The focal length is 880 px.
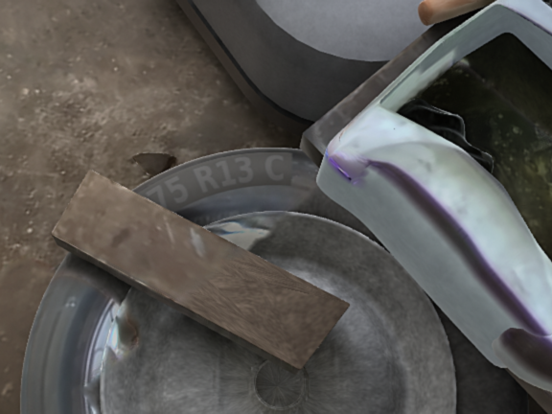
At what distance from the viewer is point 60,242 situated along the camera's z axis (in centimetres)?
93.6

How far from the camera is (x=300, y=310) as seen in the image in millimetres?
921

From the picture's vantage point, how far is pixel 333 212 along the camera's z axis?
3.294ft

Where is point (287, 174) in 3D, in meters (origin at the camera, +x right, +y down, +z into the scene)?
(0.013, -0.037, 1.004)

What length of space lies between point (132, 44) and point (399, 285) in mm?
519

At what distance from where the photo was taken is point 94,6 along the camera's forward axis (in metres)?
1.242

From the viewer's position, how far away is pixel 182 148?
1.187 meters

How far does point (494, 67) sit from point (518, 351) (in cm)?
23.5

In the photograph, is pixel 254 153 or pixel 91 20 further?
pixel 91 20

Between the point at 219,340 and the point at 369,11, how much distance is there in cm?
40.3

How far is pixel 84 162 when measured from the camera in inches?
45.93

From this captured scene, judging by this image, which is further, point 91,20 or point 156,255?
point 91,20

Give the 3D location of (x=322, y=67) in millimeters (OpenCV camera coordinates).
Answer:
(53, -158, 998)

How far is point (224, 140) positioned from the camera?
119.7 cm

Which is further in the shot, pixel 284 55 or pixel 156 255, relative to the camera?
pixel 284 55

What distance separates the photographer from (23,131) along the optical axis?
1172mm

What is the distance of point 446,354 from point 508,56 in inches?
15.68
